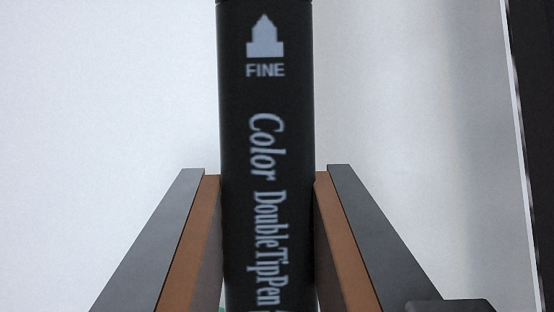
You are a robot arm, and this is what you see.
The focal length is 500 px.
Q: How far apart, point to point, are the surface at (260,196) and the surface at (497,40)?
A: The real-world distance between the surface at (260,196) and the surface at (497,40) is approximately 5.2 cm.
Q: How far apart, point to point, are the surface at (155,107) and the surface at (272,284)?
A: The real-world distance between the surface at (155,107) and the surface at (272,284) is approximately 9.4 cm.
Q: How far apart, point to point, are the surface at (295,289) and the surface at (371,172)?
A: The real-world distance between the surface at (295,289) and the surface at (371,172) is approximately 5.5 cm.
Q: Need the closer of the surface at (260,196) and the surface at (116,87) to the camera.
A: Looking at the surface at (260,196) and the surface at (116,87), what sits nearer the lens is the surface at (260,196).
Q: Is the surface at (295,289) nearer the camera than the surface at (155,107), or is it the reverse?
A: Between the surface at (295,289) and the surface at (155,107), the one that comes first in depth is the surface at (295,289).
Q: What's the camera depth reading for the surface at (371,172)?
A: The estimated depth of the surface at (371,172) from the camera is 12.3 cm.
Q: From the camera, how far is the surface at (497,40)?
A: The z-distance from the camera to the surface at (497,40) is 9.0 cm.
